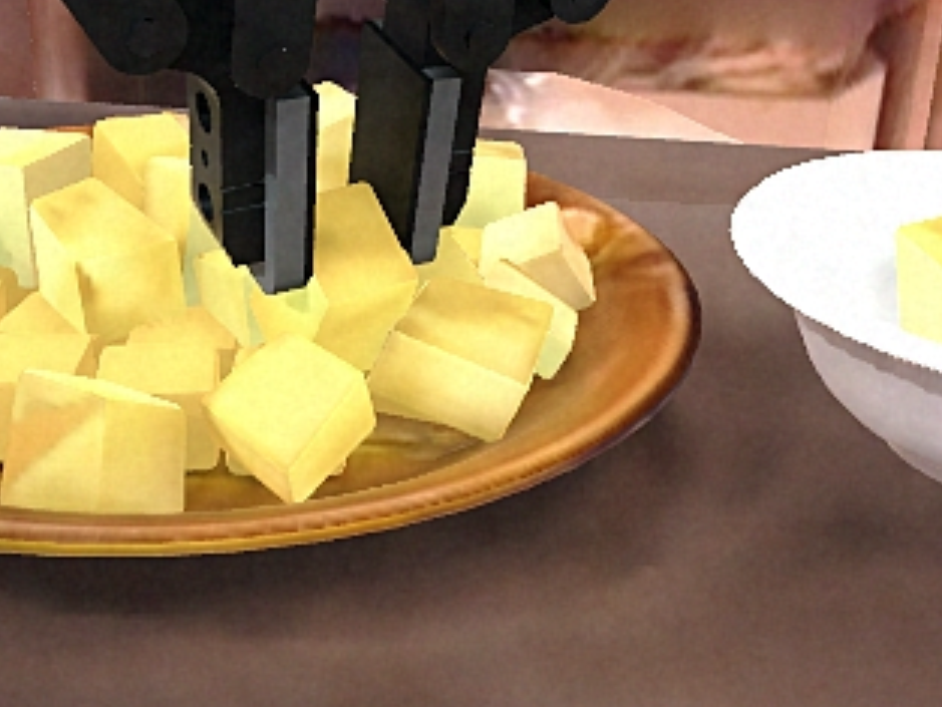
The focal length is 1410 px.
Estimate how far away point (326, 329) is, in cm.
23.0
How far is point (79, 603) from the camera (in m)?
0.219
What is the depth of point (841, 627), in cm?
23.0
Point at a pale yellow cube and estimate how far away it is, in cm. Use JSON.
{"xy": [290, 416], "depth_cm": 21.9}
